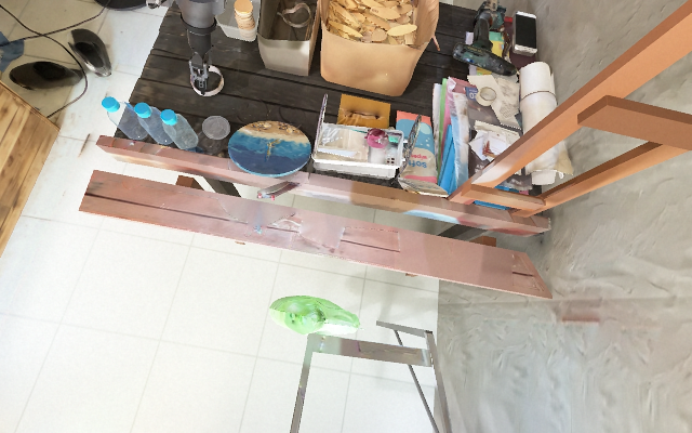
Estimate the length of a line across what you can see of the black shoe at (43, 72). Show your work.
Actual size ≈ 13.6 cm
Edge pixels: (42, 60), (45, 88)
Apparent size = √((45 − 42)² + (88 − 60)²) = 28 px
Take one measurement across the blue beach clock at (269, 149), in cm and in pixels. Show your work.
Actual size ≈ 19.9 cm
Edge pixels: (228, 149), (311, 149)
Apparent size = 311 − 228 = 83 px
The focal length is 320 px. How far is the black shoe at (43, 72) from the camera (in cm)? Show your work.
Depth = focal length × actual size / apparent size = 320 × 13.6 / 28 = 155.4 cm
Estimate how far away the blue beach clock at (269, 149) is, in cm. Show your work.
Depth = focal length × actual size / apparent size = 320 × 19.9 / 83 = 76.7 cm
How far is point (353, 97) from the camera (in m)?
0.85
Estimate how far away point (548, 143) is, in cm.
50.2
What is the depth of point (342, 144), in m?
0.74
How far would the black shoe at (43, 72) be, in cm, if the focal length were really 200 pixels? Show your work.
Depth = focal length × actual size / apparent size = 200 × 13.6 / 28 = 97.1 cm
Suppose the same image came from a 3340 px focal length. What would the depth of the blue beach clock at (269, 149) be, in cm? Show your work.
Depth = focal length × actual size / apparent size = 3340 × 19.9 / 83 = 800.8 cm
